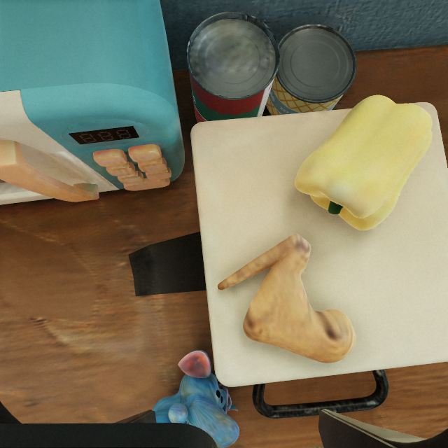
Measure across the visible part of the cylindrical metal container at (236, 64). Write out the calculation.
True size ≈ 6.2 cm
Endpoints: (189, 69), (279, 60)
Apparent size = √((279 - 189)² + (69 - 60)²) = 90 px
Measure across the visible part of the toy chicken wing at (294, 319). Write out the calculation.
True size ≈ 5.9 cm
Endpoints: (258, 256), (320, 362)
Apparent size = √((320 - 258)² + (362 - 256)²) = 123 px
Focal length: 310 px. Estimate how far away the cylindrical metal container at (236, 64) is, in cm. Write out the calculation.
Distance from the camera = focal length × true size / apparent size = 310 × 6.2 / 90 = 21.4 cm
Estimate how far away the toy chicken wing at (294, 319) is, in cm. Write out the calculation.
Distance from the camera = focal length × true size / apparent size = 310 × 5.9 / 123 = 14.9 cm
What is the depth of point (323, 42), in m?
0.245
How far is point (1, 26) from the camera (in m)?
0.136
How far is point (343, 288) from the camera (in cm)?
17.4
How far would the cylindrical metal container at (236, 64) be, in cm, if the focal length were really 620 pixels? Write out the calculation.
Distance from the camera = focal length × true size / apparent size = 620 × 6.2 / 90 = 42.7 cm
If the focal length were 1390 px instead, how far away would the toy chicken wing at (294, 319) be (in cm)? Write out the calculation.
Distance from the camera = focal length × true size / apparent size = 1390 × 5.9 / 123 = 66.7 cm
